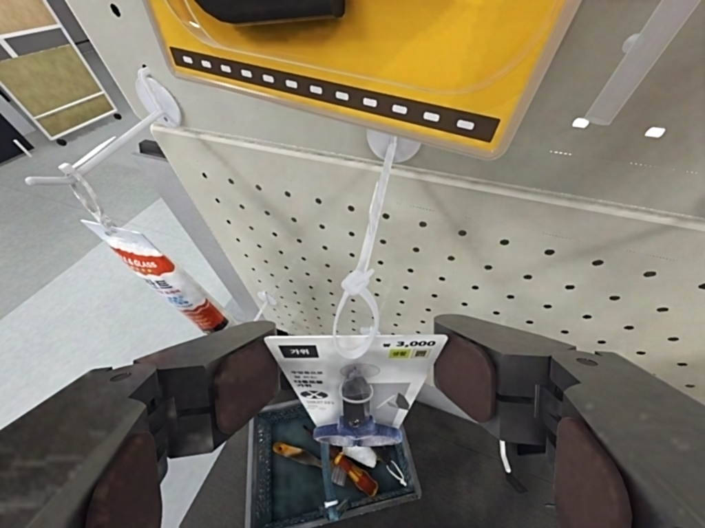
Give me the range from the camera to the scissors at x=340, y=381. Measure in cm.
around 14.2 cm

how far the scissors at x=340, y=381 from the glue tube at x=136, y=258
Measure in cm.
around 17.5 cm

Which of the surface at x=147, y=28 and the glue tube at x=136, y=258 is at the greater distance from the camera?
the glue tube at x=136, y=258

